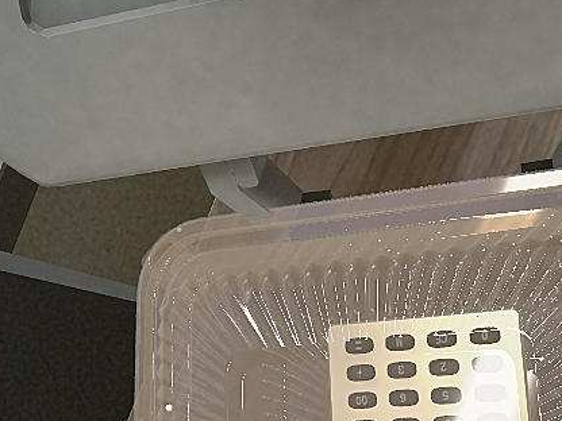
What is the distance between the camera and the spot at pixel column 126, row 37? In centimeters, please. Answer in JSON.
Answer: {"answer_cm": 17}
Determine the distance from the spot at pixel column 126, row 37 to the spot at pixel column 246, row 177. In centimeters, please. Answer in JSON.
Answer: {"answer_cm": 5}
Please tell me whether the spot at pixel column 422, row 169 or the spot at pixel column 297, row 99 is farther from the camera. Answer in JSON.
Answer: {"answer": "spot at pixel column 422, row 169"}
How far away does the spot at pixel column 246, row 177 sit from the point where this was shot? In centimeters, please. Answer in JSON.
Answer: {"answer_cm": 19}
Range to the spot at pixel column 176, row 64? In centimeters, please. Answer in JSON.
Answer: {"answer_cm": 17}
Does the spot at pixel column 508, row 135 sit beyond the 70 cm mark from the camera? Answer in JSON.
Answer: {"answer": false}
